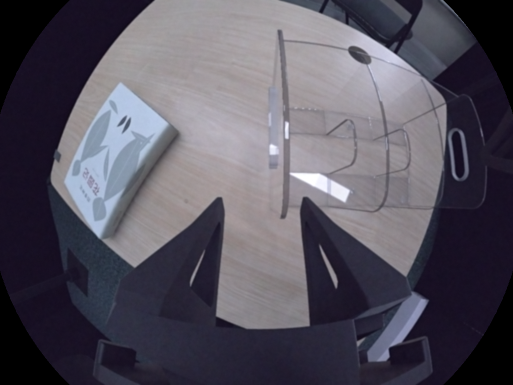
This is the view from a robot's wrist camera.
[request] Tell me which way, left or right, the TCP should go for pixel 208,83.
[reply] left
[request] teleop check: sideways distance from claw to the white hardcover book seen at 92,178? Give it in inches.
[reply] 10.3 inches left
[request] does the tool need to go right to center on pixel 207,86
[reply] no
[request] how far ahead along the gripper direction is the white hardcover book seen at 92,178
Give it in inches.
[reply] approx. 3.5 inches
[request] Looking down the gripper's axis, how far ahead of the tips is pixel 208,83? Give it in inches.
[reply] approx. 8.4 inches
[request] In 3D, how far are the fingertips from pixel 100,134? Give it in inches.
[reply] approx. 11.3 inches
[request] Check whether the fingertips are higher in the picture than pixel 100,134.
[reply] no
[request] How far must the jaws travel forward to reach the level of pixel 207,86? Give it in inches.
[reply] approx. 8.3 inches
